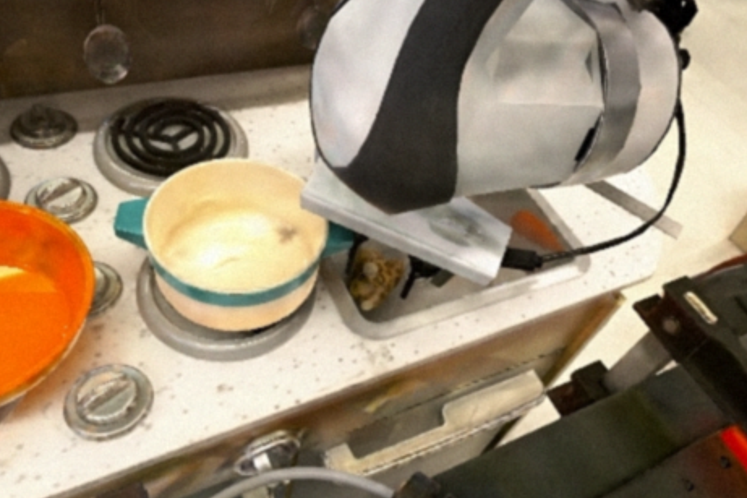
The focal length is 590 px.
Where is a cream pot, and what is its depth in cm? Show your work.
Pixel: (230, 263)
Endpoints: (172, 175), (298, 306)
Apparent size = √((298 − 172)² + (306 − 175)²) = 182 px
Real size ≈ 13.0 cm
Depth = focal length × real size / apparent size = 590 × 13.0 / 182 = 42.1 cm
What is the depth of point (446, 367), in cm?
49.7
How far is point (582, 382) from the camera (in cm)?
35.5
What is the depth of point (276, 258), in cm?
46.1
